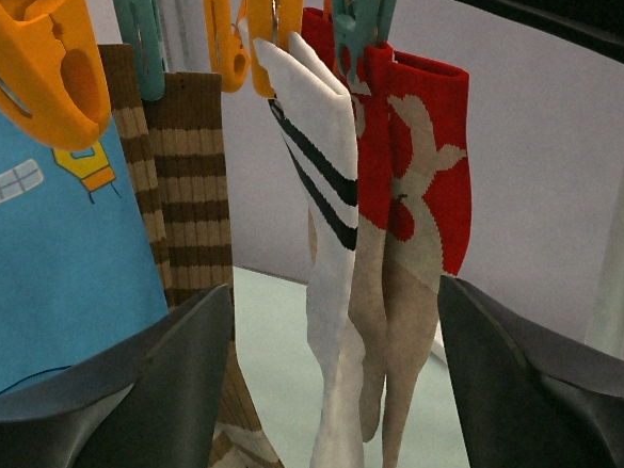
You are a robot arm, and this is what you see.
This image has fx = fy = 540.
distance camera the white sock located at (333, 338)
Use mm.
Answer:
about 172 mm
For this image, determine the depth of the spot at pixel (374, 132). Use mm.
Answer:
about 226 mm
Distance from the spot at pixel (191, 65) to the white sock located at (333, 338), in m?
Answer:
about 0.575 m
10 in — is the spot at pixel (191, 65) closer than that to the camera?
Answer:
nope
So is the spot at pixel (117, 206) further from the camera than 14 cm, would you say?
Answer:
yep
